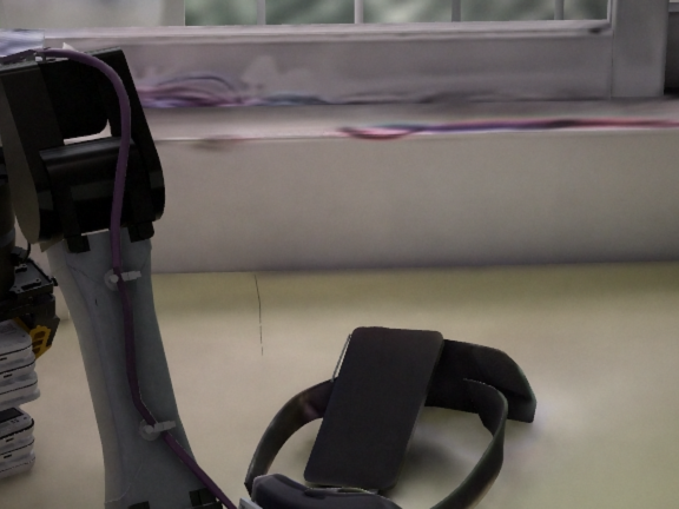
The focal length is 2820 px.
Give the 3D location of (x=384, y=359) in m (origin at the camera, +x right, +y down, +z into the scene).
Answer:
(0.037, 0.087, 2.314)

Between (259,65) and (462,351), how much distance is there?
0.40 m

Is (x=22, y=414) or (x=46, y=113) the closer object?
(x=46, y=113)

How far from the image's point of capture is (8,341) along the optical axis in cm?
222.2

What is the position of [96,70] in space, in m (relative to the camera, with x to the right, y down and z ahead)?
(-0.166, -0.126, 1.923)

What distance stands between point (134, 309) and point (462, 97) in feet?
2.56

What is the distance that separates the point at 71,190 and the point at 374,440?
474 mm

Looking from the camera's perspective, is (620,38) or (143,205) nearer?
(143,205)

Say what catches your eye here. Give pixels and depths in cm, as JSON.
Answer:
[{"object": "black headband rig", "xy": [465, 387], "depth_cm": 234.2}, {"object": "white rounded slab", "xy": [5, 405], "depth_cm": 223.3}, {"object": "black phone", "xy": [377, 454], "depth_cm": 225.3}]

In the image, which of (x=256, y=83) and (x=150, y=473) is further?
(x=256, y=83)

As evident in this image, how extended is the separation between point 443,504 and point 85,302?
1.349 feet

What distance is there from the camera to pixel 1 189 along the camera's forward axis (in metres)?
2.15

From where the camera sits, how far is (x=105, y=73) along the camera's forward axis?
6.234 feet

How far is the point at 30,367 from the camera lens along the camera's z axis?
88.00 inches

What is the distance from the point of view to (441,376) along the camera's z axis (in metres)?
2.35

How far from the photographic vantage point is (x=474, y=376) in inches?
91.90

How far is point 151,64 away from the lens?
2579 millimetres

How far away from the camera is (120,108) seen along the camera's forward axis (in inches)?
74.23
